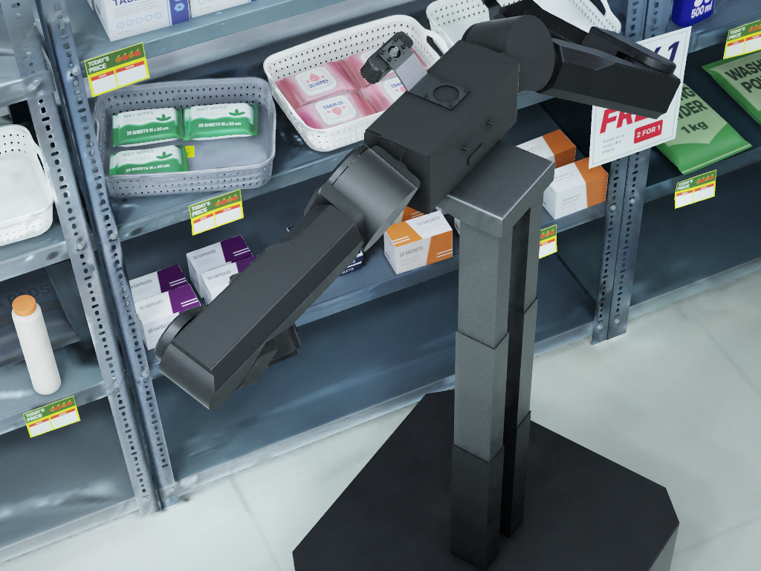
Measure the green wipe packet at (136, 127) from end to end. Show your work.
True size ≈ 13.5 cm
Edge pixels: (112, 130), (182, 123)
Apparent size = √((182 - 112)² + (130 - 123)²) = 70 px
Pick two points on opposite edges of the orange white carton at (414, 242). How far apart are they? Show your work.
True size ≈ 15.7 cm
Edge pixels: (384, 252), (452, 231)
Apparent size = √((452 - 384)² + (252 - 231)²) = 71 px
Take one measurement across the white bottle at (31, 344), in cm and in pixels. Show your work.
True size ≈ 5.4 cm
Edge pixels: (21, 348), (49, 340)
Apparent size = √((49 - 21)² + (348 - 340)²) = 29 px
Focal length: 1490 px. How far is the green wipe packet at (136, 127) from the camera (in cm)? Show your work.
Depth = focal length × true size / apparent size = 1490 × 13.5 / 70 = 287.4 cm
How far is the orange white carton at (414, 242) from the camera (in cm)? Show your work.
Depth = focal length × true size / apparent size = 1490 × 15.7 / 71 = 329.5 cm
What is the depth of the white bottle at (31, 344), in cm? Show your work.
Depth = focal length × true size / apparent size = 1490 × 5.4 / 29 = 277.4 cm
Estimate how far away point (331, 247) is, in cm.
204.4
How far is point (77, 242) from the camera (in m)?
2.69
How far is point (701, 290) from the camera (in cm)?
367.7
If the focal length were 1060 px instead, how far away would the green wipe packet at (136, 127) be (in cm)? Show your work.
Depth = focal length × true size / apparent size = 1060 × 13.5 / 70 = 204.4 cm
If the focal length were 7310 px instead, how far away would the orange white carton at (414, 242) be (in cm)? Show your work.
Depth = focal length × true size / apparent size = 7310 × 15.7 / 71 = 1616.4 cm
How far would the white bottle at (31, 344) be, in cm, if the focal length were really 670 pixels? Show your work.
Depth = focal length × true size / apparent size = 670 × 5.4 / 29 = 124.8 cm
